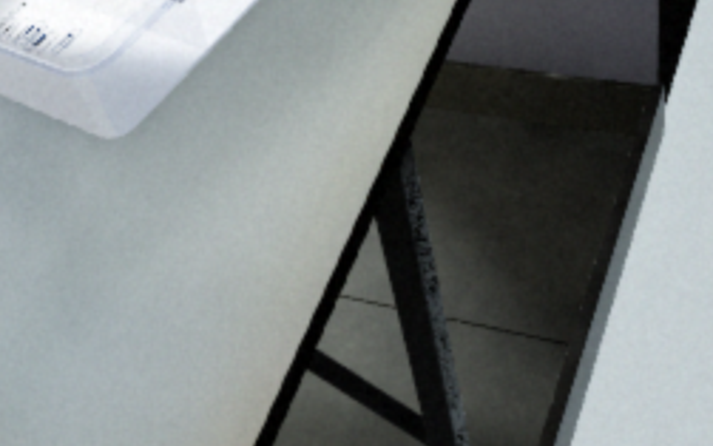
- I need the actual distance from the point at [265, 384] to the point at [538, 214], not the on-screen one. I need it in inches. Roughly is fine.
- Roughly 41 in
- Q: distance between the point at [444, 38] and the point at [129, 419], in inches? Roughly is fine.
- Roughly 12 in
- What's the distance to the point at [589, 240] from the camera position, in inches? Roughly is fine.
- Roughly 64 in
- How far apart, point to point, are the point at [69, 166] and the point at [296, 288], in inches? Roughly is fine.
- Roughly 7 in
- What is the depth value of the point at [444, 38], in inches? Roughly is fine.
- Roughly 31 in
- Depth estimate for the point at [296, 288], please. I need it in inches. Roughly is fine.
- Roughly 27 in
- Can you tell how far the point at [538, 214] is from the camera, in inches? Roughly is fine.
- Roughly 65 in
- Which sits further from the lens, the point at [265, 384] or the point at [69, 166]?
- The point at [69, 166]
